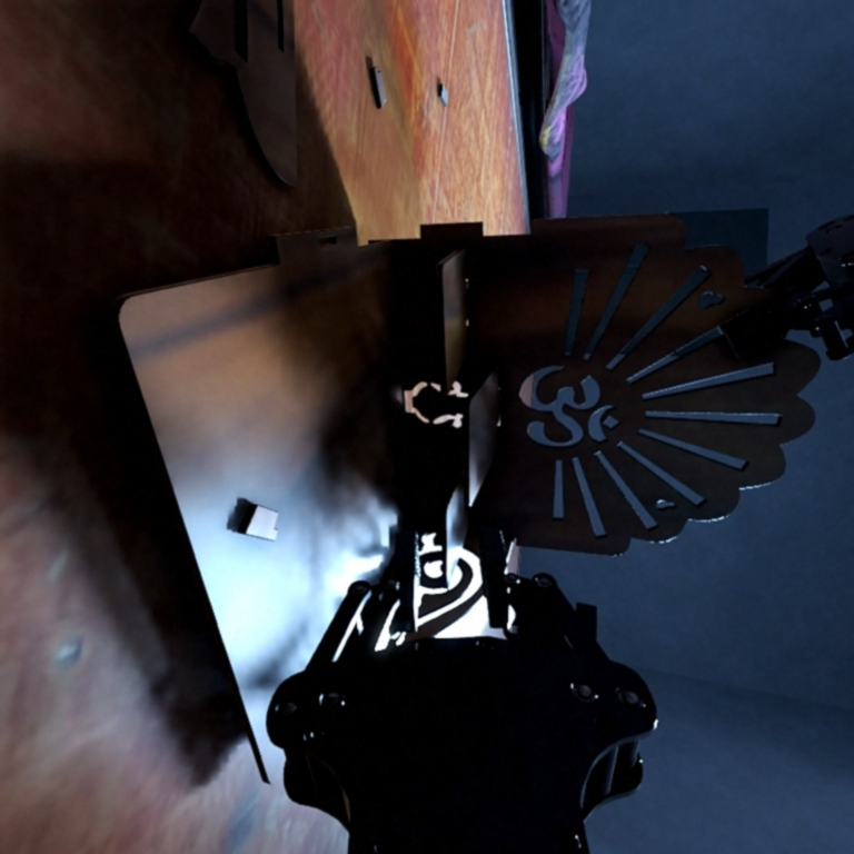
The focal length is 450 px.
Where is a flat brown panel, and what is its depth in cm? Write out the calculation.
Position in the image: (452, 337)
Endpoints: (450, 254), (455, 379)
Span in pixels = √((455 − 450)² + (379 − 254)²) = 125 px
Actual span ≈ 5.7 cm
Depth = focal length × actual span ÷ span in pixels = 450 × 5.7 ÷ 125 = 20.5 cm
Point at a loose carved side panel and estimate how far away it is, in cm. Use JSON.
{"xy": [256, 70], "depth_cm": 14.9}
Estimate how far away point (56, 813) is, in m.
0.108
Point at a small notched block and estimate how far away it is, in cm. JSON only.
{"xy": [262, 517], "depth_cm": 14.5}
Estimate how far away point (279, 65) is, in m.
0.161
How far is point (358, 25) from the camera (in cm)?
22.2
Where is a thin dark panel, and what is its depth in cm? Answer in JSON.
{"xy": [483, 442], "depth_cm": 23.4}
